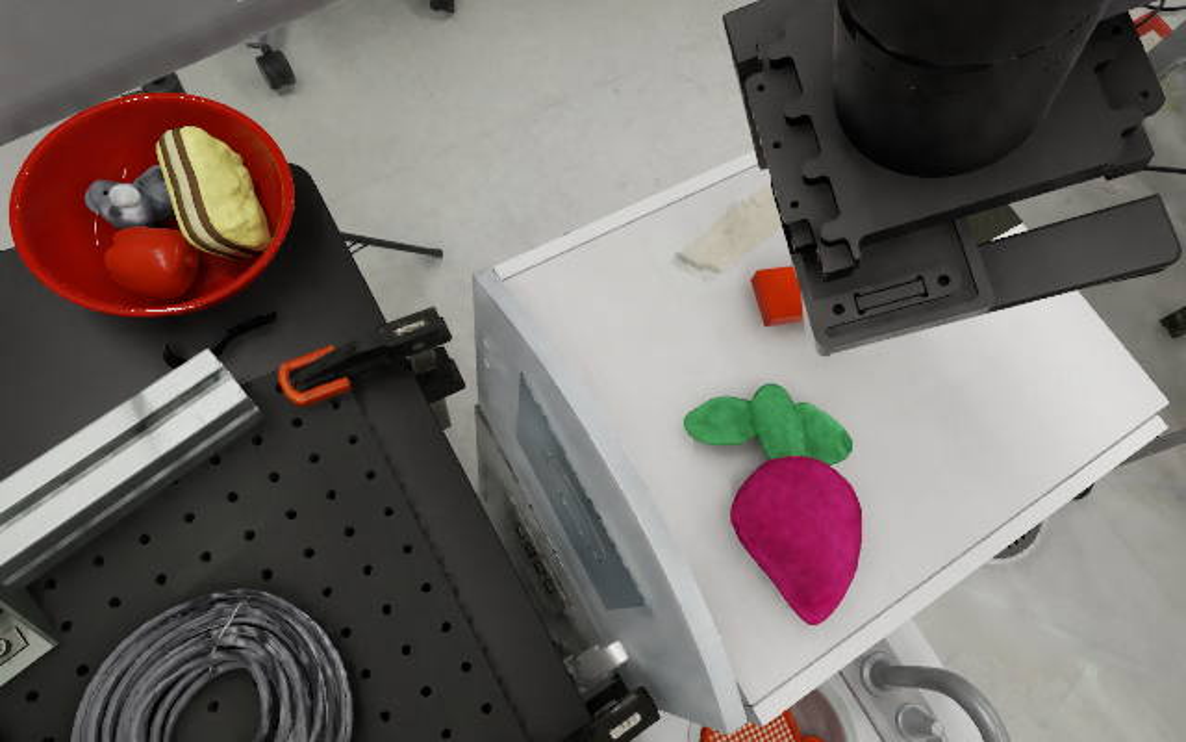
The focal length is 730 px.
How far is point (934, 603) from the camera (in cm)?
119.3
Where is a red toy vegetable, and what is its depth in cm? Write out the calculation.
Position in the image: (160, 271)
Opposite edges: (144, 294), (158, 228)
Span in the image = √((158 − 144)² + (294 − 228)²) = 67 px
Physical span ≈ 4.3 cm
Depth = focal length × physical span / span in the image = 730 × 4.3 / 67 = 46.9 cm
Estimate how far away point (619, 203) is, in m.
1.383
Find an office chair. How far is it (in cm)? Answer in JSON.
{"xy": [271, 63], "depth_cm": 131.7}
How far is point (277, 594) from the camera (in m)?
0.419
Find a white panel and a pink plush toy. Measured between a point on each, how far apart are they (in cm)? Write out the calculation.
White panel: at (562, 442), depth ≈ 35.9 cm
Pink plush toy: at (788, 511), depth ≈ 32.2 cm
Difference across the image ≈ 10.5 cm
Depth difference = 35.9 − 32.2 = 3.7 cm
Straight-line distance = √(difference across the image² + depth difference²) = √(10.5² + 3.7²) = 11.1 cm
